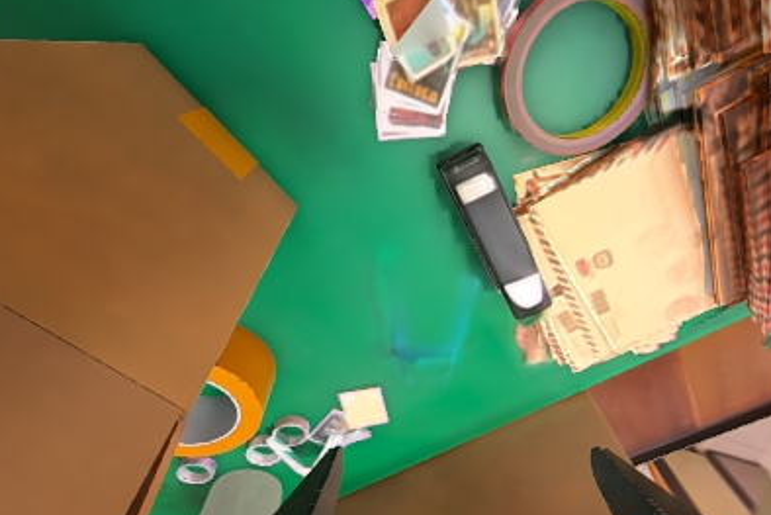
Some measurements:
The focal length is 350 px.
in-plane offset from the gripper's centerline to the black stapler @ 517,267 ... Right: 53 millimeters and up: 10 millimeters
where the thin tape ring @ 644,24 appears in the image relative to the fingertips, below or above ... Above
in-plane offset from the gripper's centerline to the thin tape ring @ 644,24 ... Right: 118 millimeters and up: 152 millimeters
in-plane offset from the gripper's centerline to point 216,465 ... Left: 217 millimeters and down: 220 millimeters
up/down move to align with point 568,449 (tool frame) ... Down: 190 millimeters
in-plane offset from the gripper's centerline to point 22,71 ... Left: 146 millimeters and up: 99 millimeters
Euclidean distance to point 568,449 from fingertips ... 334 millimeters
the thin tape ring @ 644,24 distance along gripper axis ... 134 millimeters
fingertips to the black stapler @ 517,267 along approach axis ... 146 millimeters
